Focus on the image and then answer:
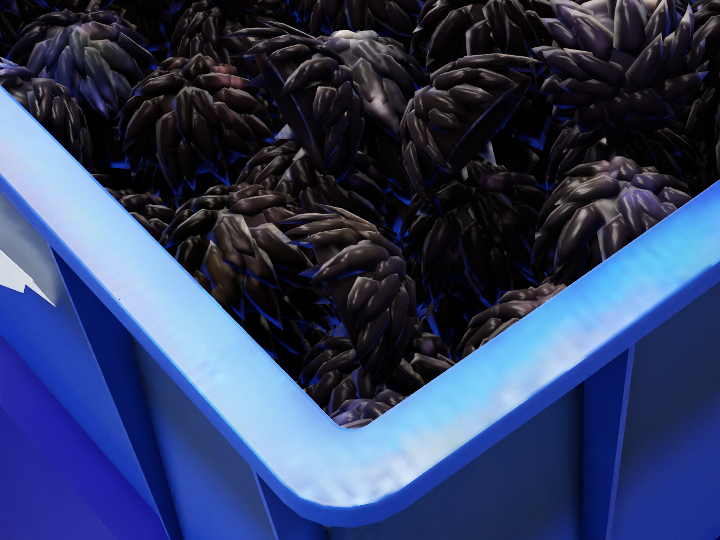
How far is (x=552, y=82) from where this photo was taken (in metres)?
0.66

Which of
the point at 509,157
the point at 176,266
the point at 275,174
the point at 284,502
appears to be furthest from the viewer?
the point at 509,157

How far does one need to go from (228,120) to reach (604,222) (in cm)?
18.2

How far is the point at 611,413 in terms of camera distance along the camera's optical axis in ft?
1.72

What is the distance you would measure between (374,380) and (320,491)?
6.08 inches

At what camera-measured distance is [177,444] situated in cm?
61.5

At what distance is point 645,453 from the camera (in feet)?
1.91

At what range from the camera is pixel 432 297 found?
66.9 cm

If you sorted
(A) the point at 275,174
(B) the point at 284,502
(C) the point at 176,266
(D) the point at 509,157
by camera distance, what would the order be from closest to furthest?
(B) the point at 284,502, (C) the point at 176,266, (A) the point at 275,174, (D) the point at 509,157

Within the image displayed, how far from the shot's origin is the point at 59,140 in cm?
69.6

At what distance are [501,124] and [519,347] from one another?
7.76 inches

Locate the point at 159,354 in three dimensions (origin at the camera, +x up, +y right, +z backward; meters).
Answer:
(-0.023, -0.055, -0.495)

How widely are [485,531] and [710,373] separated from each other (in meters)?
0.10

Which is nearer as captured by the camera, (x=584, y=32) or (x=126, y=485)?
(x=584, y=32)

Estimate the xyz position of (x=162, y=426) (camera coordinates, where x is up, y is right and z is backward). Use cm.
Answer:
(-5.4, -6.8, -61.9)

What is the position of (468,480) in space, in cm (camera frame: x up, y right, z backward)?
(-6.0, 3.1, -51.4)

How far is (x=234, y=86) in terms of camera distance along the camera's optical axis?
730mm

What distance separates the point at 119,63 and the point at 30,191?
21.9 cm

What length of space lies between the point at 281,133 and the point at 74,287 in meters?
0.15

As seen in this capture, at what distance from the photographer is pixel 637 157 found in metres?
0.67

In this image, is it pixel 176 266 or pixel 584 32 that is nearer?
pixel 176 266

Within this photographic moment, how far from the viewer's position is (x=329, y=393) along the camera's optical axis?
0.61 metres

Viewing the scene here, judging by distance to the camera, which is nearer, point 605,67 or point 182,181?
point 605,67
